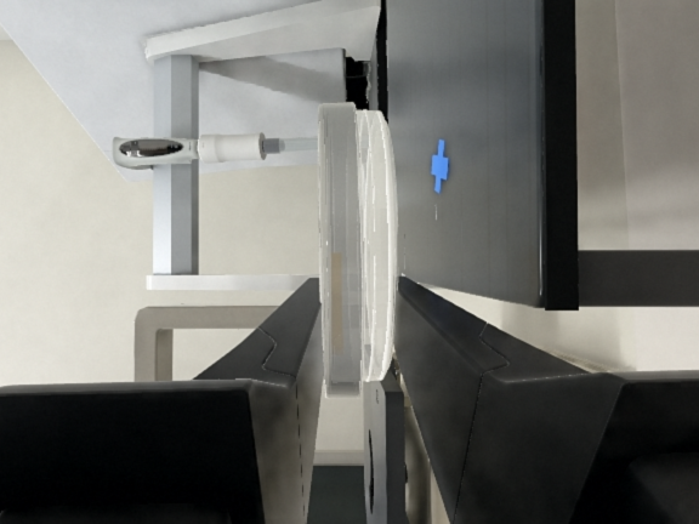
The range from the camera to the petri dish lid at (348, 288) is 87 millimeters.
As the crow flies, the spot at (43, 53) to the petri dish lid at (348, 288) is 573 millimeters.
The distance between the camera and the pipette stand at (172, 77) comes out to 435 millimeters.
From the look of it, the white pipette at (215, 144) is 378 millimeters from the camera.
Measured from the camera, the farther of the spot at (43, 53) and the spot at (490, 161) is the spot at (43, 53).
